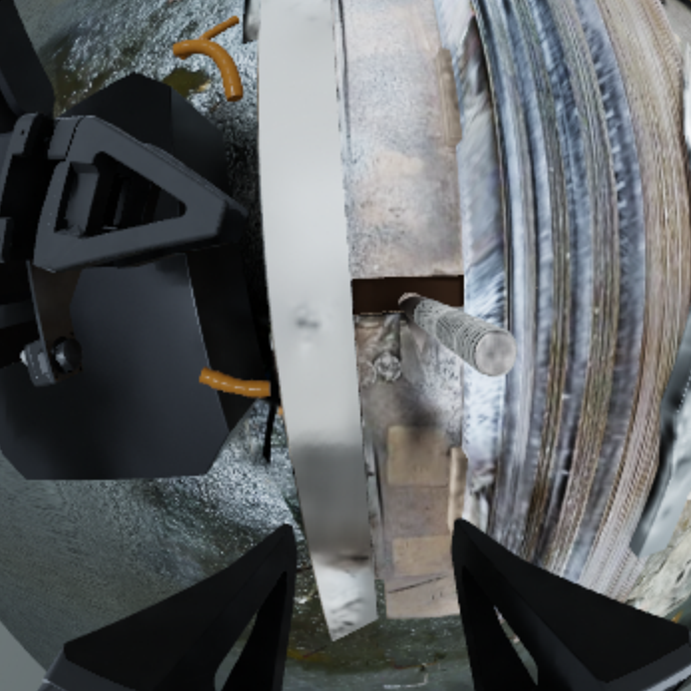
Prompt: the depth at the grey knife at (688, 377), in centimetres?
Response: The grey knife at (688, 377) sits 6.3 centimetres from the camera.

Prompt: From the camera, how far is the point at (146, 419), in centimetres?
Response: The camera sees the point at (146, 419) at a depth of 44.8 centimetres.

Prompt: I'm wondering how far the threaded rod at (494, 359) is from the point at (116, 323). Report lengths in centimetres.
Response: The Euclidean distance from the point at (116, 323) to the threaded rod at (494, 359) measures 49.4 centimetres.

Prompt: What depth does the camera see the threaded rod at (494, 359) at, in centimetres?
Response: The threaded rod at (494, 359) has a depth from the camera of 7.4 centimetres.

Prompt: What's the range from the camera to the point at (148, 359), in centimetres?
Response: The depth of the point at (148, 359) is 43.0 centimetres.

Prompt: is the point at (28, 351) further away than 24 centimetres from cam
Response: No.

